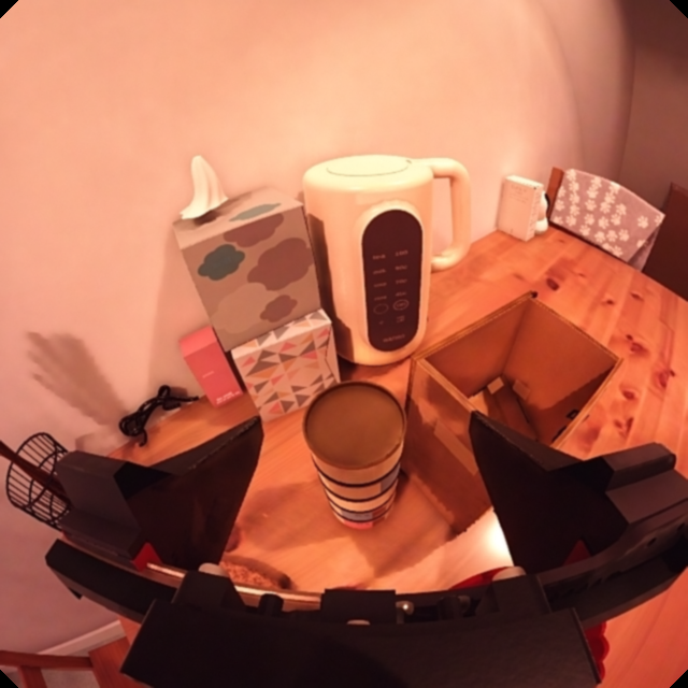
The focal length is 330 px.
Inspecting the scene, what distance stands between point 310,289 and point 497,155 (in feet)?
1.919

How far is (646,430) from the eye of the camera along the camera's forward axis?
1.026 ft

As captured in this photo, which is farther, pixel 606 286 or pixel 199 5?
pixel 606 286

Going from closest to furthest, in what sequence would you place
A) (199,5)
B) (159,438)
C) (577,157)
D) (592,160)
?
1. (199,5)
2. (159,438)
3. (577,157)
4. (592,160)

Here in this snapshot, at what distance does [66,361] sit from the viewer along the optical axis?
0.916 feet

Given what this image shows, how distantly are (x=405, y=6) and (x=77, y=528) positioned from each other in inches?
23.35

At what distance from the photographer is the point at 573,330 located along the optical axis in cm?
23.6

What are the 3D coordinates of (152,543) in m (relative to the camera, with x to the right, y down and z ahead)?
(-0.048, 0.050, 0.062)

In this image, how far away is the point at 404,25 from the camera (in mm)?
300

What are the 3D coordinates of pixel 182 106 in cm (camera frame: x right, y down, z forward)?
(-15.8, -23.2, 23.2)

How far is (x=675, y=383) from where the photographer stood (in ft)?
1.158

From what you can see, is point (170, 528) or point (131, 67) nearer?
point (170, 528)

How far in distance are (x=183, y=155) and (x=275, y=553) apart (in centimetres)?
41.6

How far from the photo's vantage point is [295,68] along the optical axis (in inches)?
10.74

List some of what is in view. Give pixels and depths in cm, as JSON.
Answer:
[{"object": "grey tissue box", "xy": [253, 267], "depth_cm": 28.8}, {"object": "electric kettle", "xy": [356, 198], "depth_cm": 28.2}, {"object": "can", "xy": [354, 428], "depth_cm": 20.6}, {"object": "patterned box", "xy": [269, 367], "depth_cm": 34.6}]

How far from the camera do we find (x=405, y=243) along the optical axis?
31.2cm

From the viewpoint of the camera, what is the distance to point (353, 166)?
0.315 meters

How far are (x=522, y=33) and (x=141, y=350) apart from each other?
0.972m
